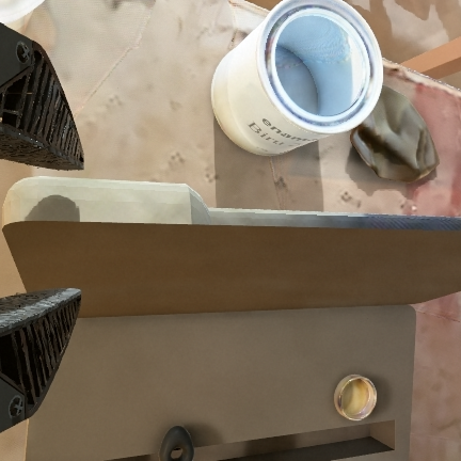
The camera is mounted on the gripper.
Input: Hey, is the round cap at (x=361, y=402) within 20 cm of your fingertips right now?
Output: No
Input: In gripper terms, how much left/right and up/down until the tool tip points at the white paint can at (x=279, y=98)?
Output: Right 4.4 cm / up 10.0 cm
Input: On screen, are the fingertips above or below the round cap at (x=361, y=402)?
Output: Above
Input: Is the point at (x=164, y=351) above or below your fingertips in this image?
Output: Below
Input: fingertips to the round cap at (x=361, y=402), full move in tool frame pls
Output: Right 10.9 cm / down 15.5 cm / forward 32.5 cm
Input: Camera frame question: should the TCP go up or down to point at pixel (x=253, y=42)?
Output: Up
